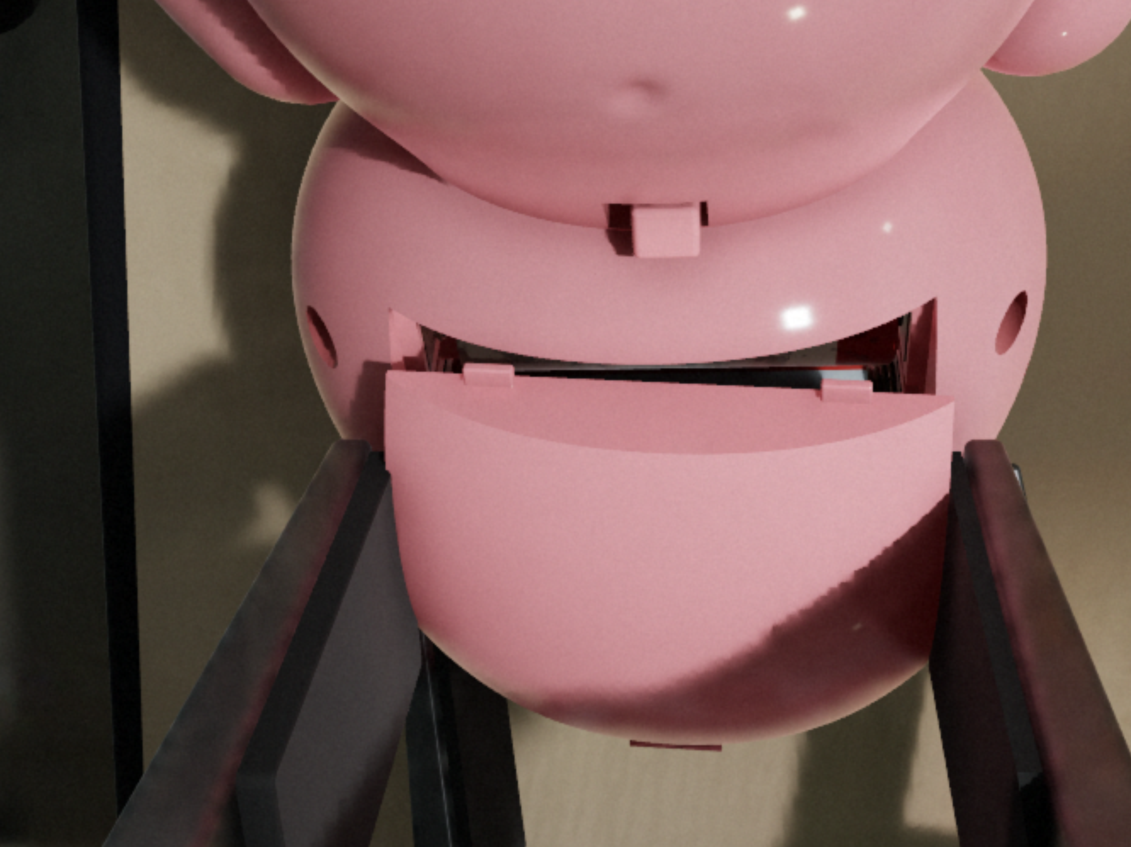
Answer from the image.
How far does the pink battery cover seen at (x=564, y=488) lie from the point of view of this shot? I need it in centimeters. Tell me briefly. Somewhere near 15.7 cm.
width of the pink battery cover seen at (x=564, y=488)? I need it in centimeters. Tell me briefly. Maybe 5.7 cm.
